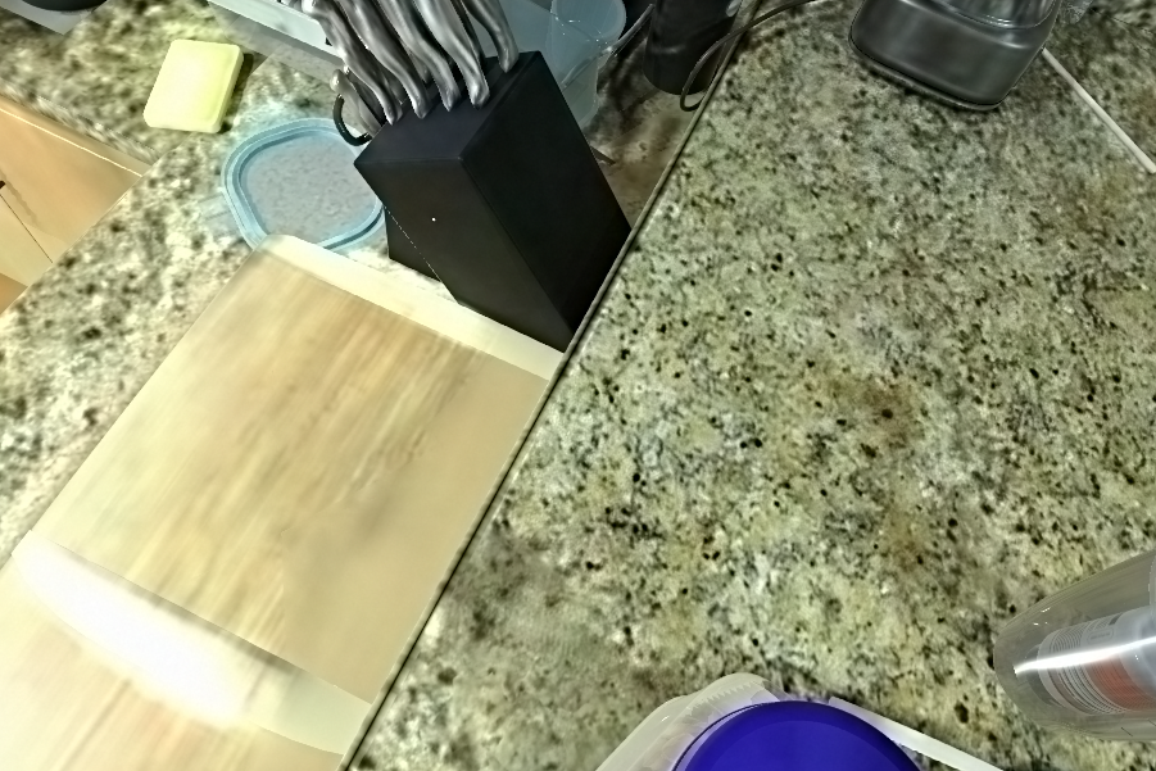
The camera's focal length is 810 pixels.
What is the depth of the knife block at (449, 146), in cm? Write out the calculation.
Physical size ≈ 16.8 cm
Edges: (370, 187), (560, 90)
Size in the image = √((560 - 370)² + (187 - 90)²) = 213 px
Distance = focal length · physical size / size in the image = 810 · 16.8 / 213 = 63.9 cm
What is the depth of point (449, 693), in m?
0.48
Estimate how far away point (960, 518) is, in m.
0.57
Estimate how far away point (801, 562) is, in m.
0.55
